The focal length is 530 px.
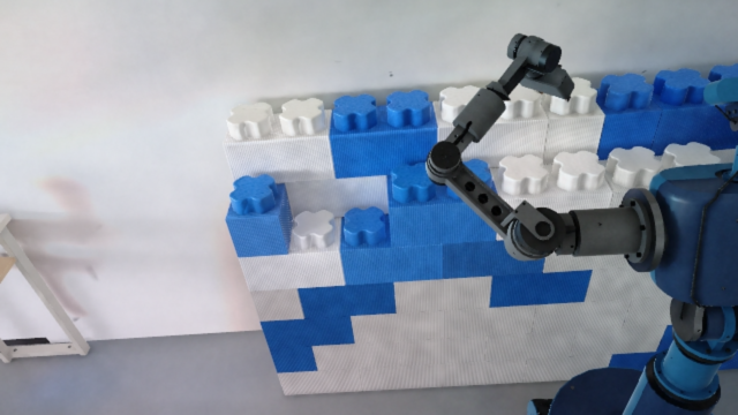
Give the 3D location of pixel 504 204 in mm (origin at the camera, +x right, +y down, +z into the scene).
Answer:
(288, -6, 1129)

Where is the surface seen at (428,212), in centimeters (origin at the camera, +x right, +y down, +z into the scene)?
(16.4, 1.4, 146.2)

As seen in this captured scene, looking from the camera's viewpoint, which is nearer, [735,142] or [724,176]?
[724,176]

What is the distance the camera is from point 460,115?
3.657 feet

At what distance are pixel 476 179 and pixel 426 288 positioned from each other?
2.003 ft

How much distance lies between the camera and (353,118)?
1473mm

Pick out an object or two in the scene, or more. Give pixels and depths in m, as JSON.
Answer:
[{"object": "blue block", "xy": [363, 266], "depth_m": 1.597}, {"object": "white block", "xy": [298, 268], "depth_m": 1.597}]

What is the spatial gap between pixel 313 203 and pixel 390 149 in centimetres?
30.5

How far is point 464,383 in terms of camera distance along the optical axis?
6.569ft

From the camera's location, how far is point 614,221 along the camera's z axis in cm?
101.4

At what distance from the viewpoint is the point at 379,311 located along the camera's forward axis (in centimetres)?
173.1

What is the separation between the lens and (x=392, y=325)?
1.779m

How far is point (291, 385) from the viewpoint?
6.570 feet

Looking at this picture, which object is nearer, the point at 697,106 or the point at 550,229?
the point at 550,229

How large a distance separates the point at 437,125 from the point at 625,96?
0.505m

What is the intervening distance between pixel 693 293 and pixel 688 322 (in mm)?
125

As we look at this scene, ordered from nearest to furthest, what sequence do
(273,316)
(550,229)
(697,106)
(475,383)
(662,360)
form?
(550,229)
(662,360)
(697,106)
(273,316)
(475,383)

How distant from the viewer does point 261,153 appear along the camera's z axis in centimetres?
151.5
